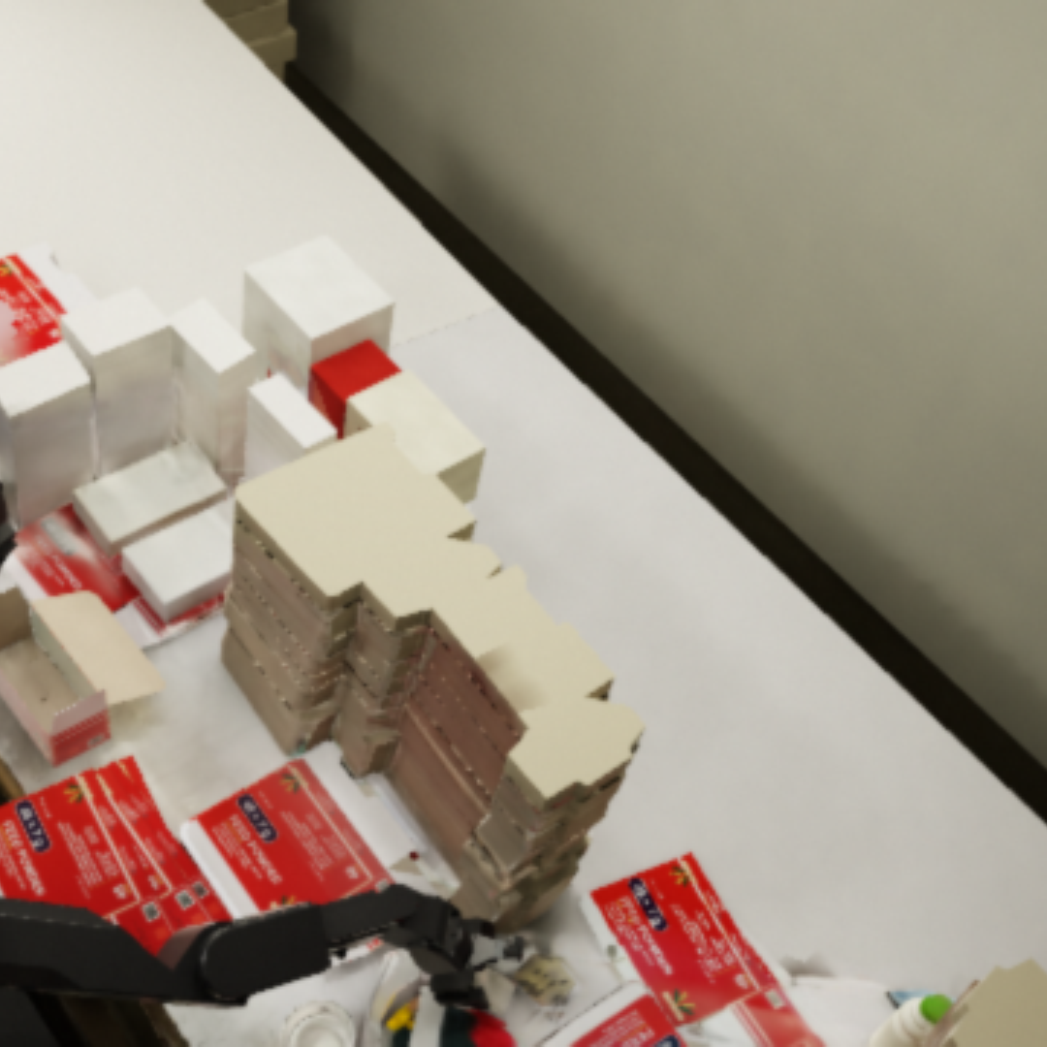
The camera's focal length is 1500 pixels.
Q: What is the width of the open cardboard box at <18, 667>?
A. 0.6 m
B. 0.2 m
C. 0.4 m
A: B. 0.2 m
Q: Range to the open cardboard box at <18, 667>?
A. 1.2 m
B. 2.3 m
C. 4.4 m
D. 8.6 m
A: B. 2.3 m
